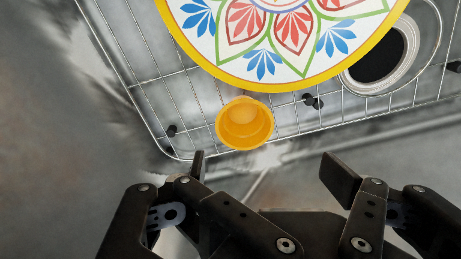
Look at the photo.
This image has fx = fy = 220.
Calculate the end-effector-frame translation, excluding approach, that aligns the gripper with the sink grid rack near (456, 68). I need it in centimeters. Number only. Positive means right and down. (28.6, -5.9)
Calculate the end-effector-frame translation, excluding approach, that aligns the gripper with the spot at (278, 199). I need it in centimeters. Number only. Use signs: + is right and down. (4.5, 10.6)
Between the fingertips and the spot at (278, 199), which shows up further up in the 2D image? the fingertips
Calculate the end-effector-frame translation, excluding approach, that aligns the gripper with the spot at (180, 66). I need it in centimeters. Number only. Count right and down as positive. (-8.6, -6.0)
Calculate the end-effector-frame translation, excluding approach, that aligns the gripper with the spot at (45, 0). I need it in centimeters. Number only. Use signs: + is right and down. (-21.4, -13.0)
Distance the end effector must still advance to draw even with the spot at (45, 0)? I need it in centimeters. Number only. 11.9
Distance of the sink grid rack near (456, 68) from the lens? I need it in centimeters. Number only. 29.2
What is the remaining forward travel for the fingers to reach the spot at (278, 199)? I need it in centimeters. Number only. 8.7
